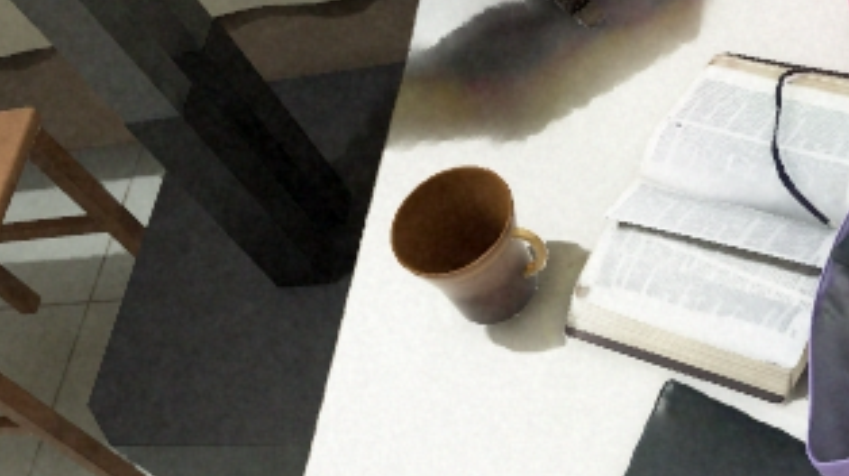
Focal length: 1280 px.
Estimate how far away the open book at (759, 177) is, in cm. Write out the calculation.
True span: about 23.7 cm
Opposite edges: (666, 367), (814, 68)
Apparent span = sqrt((814 - 666)^2 + (367 - 68)^2) = 334 px
Depth = focal length * true span / apparent span = 1280 * 23.7 / 334 = 90.8 cm
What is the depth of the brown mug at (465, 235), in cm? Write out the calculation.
True span: about 11.2 cm
Opposite edges: (416, 186), (529, 299)
Apparent span = sqrt((529 - 416)^2 + (299 - 186)^2) = 160 px
Depth = focal length * true span / apparent span = 1280 * 11.2 / 160 = 89.6 cm
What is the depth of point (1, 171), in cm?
172.2
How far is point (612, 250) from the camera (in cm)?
88.1
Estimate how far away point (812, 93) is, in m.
0.869
